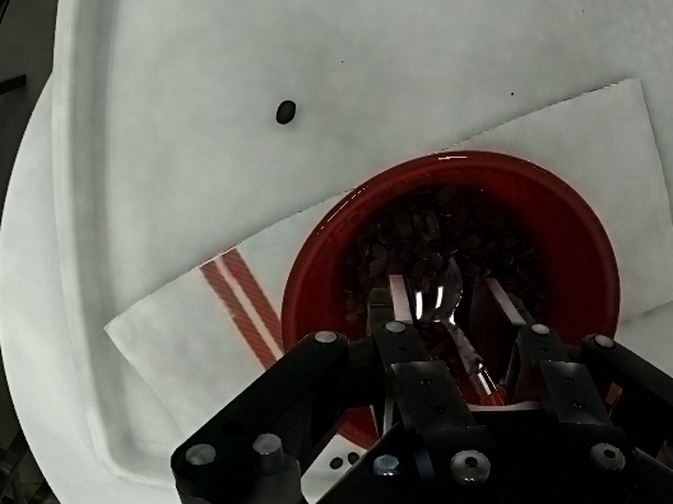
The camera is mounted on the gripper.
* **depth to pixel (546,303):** 240 millimeters
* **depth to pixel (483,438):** 73 millimeters
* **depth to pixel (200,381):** 270 millimeters
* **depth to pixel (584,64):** 222 millimeters
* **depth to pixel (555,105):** 226 millimeters
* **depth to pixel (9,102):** 923 millimeters
